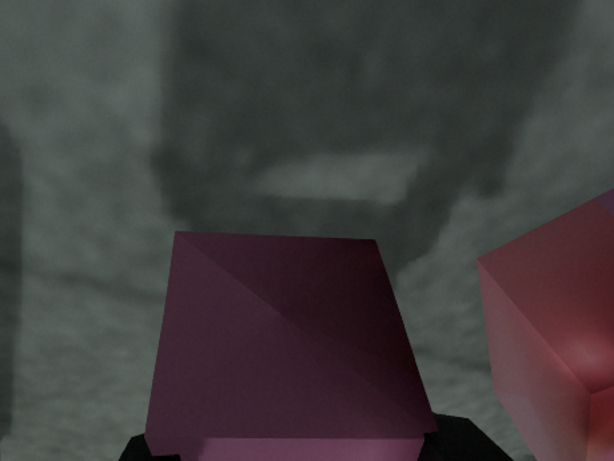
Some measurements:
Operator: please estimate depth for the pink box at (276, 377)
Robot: 95 mm.
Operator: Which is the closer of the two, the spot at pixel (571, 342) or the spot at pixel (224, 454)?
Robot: The spot at pixel (224, 454).
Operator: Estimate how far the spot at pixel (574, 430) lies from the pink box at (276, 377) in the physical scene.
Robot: 105 mm.
